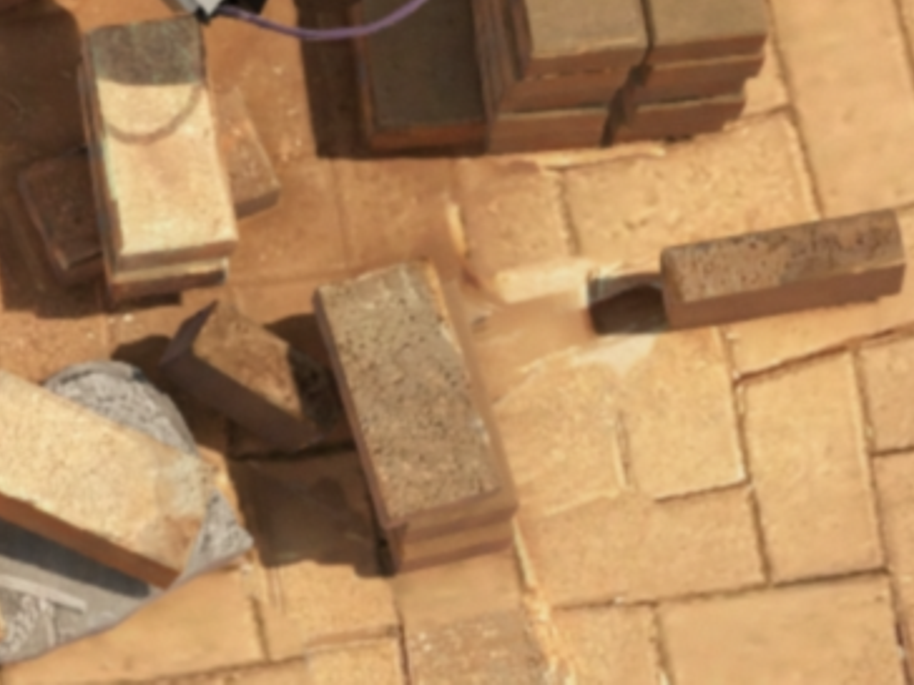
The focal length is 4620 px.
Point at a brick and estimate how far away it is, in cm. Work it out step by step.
Location: (126, 525)
Endpoints: (55, 541), (110, 419)
Size in the image = sqrt((110 - 55)**2 + (541 - 419)**2) = 134 px
True size ~ 10.7 cm
Depth = focal length * true size / size in the image = 4620 * 10.7 / 134 = 368.9 cm
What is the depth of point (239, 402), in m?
3.783
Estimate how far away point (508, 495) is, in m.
3.732
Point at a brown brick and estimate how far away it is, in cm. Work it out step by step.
Location: (397, 407)
Endpoints: (369, 271), (443, 511)
Size in the image = sqrt((443 - 369)**2 + (511 - 271)**2) = 251 px
True size ~ 20.2 cm
Depth = focal length * true size / size in the image = 4620 * 20.2 / 251 = 371.8 cm
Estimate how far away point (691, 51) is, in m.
3.752
